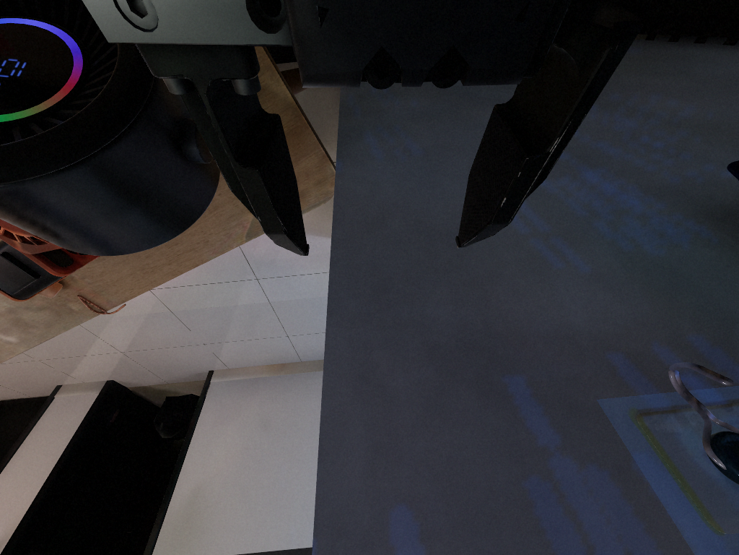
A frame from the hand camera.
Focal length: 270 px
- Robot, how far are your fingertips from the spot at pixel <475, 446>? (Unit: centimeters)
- The gap is 9.8 centimeters.
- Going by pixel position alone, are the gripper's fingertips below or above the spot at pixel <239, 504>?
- The gripper's fingertips appear above the spot at pixel <239, 504> in the image.
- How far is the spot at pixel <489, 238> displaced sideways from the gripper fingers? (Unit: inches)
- Approximately 3.6 inches right.
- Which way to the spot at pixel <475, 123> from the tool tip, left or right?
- Right, as far as I can tell.
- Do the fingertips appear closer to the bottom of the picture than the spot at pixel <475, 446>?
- No.
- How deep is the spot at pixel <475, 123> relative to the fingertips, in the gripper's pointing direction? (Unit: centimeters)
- Around 10.4 centimeters to go.
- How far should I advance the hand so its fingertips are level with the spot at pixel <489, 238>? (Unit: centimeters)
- About 6.7 centimeters.
